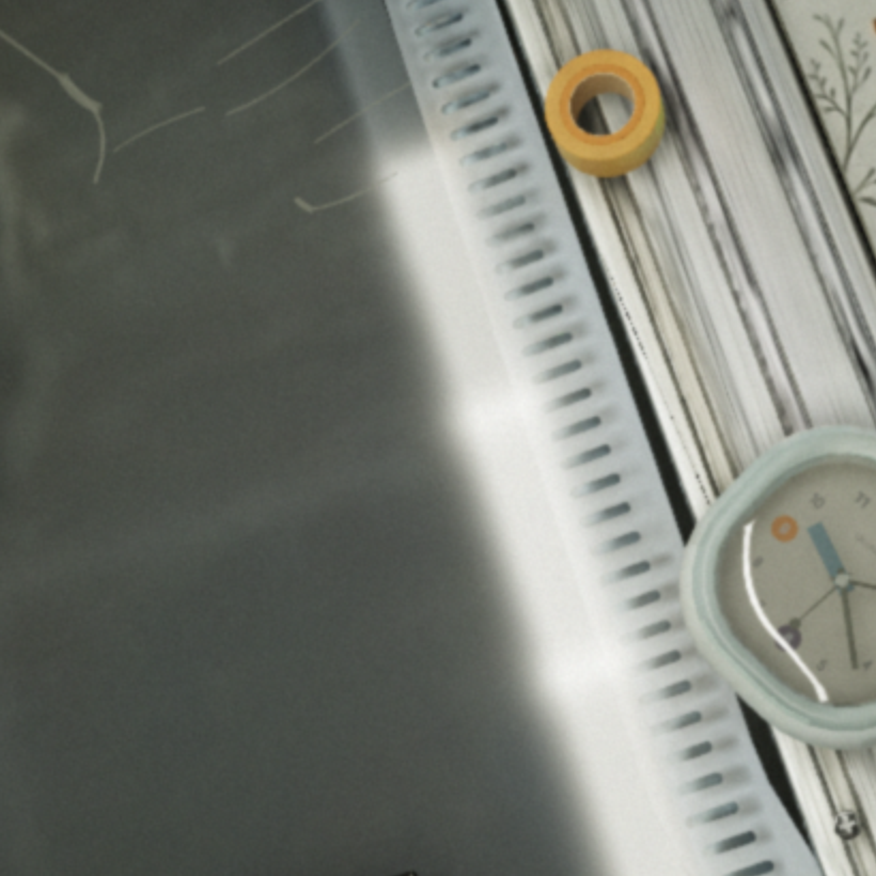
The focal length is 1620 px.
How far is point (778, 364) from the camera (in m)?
0.572
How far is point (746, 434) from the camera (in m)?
0.562
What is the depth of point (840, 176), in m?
0.585
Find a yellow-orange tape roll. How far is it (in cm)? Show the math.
Pixel: (601, 63)
Edge pixels: (585, 53), (625, 173)
Apparent size = √((625 - 585)² + (173 - 53)²) = 126 px
Physical size ≈ 4.4 cm
Distance from the camera = focal length · physical size / apparent size = 1620 · 4.4 / 126 = 56.6 cm
